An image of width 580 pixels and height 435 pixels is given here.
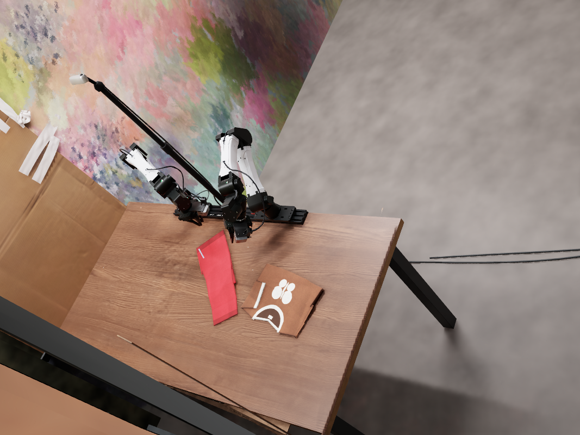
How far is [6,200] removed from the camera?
289.0cm

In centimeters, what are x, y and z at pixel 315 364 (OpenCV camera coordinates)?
(8.7, 49.7, 218.3)

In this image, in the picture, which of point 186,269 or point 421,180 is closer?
point 186,269

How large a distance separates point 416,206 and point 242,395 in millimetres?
1484

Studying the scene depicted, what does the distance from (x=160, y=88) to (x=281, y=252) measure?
1440 mm

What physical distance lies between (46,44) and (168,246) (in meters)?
1.10

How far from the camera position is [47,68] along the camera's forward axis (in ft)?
9.93

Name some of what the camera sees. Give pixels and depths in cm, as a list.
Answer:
- folded trousers (224, 283): 262.6 cm

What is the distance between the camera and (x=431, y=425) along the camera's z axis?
2636 millimetres

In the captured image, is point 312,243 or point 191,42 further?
point 191,42

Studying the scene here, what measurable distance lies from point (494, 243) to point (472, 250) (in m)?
0.11

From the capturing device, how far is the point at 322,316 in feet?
7.48

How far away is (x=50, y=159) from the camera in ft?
9.95

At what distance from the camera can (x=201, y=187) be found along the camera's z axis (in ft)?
12.41

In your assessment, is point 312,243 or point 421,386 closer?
point 312,243

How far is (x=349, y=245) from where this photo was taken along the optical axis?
94.21 inches

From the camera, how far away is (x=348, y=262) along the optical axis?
235.0 cm

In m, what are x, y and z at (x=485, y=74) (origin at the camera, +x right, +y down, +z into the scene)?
(1.082, -0.791, 3.558)
